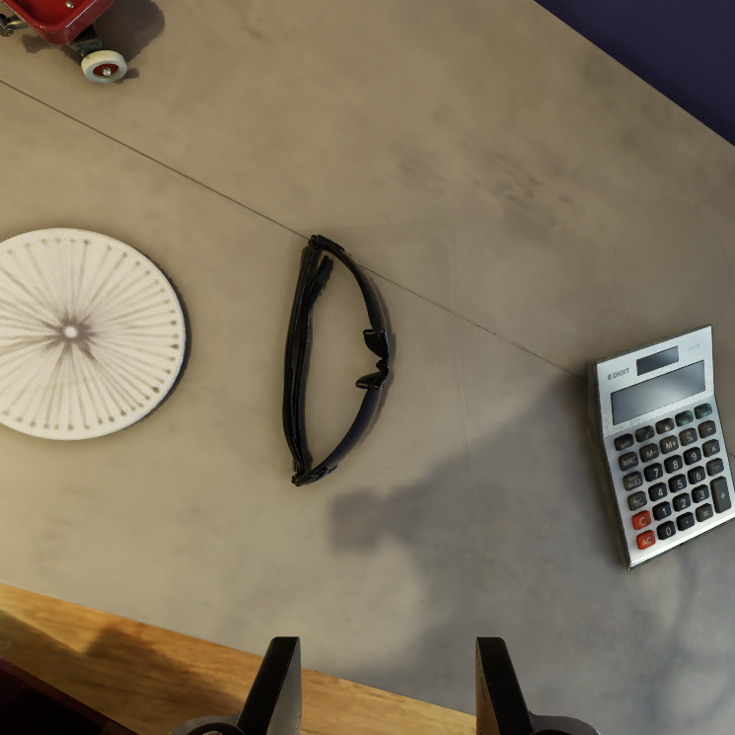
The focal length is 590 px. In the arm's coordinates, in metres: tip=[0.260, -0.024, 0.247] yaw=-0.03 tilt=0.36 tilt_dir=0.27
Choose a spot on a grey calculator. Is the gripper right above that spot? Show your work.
Grey calculator: at (655, 509)
Where the gripper would land: (277, 528)
Gap right in the picture: about 0.246 m
Gap up in the picture: about -0.002 m
Picture right, in the arm's axes = (cos(yaw), sin(yaw)) = (cos(-0.03), sin(-0.03)) = (1.000, -0.030)
Picture up, in the arm's axes = (-sin(yaw), cos(yaw)) = (0.030, 1.000)
Move = gap right * picture right + gap up * picture up = 0.246 * (1.000, -0.030) + (-0.002) * (0.030, 1.000) = (0.246, -0.009) m
Goal = tip + move = (0.260, -0.024) + (0.246, -0.009) = (0.506, -0.033) m
Length of the move = sqrt(0.246^2 + (-0.009)^2) = 0.246 m
Lined up (within 0.02 m)? 0.246 >= 0.02, so no
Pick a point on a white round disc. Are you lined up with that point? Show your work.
White round disc: at (59, 322)
Where the gripper would land: (277, 528)
Gap right in the picture: about -0.105 m
Gap up in the picture: about 0.108 m
Picture right, in the arm's axes = (cos(yaw), sin(yaw)) = (cos(-0.03), sin(-0.03)) = (1.000, -0.030)
Picture up, in the arm's axes = (-sin(yaw), cos(yaw)) = (0.030, 1.000)
Move = gap right * picture right + gap up * picture up = -0.105 * (1.000, -0.030) + 0.108 * (0.030, 1.000) = (-0.102, 0.111) m
Goal = tip + move = (0.260, -0.024) + (-0.102, 0.111) = (0.158, 0.087) m
Length of the move = sqrt((-0.102)^2 + 0.111^2) = 0.151 m
Lined up (within 0.02 m)? 0.151 >= 0.02, so no
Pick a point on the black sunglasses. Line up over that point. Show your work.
Black sunglasses: at (373, 336)
Where the gripper would land: (277, 528)
Gap right in the picture: about 0.047 m
Gap up in the picture: about 0.104 m
Picture right, in the arm's axes = (cos(yaw), sin(yaw)) = (cos(-0.03), sin(-0.03)) = (1.000, -0.030)
Picture up, in the arm's axes = (-sin(yaw), cos(yaw)) = (0.030, 1.000)
Move = gap right * picture right + gap up * picture up = 0.047 * (1.000, -0.030) + 0.104 * (0.030, 1.000) = (0.050, 0.103) m
Goal = tip + move = (0.260, -0.024) + (0.050, 0.103) = (0.310, 0.079) m
Length of the move = sqrt(0.050^2 + 0.103^2) = 0.114 m
Lined up before the move (within 0.02 m)? 0.114 >= 0.02, so no
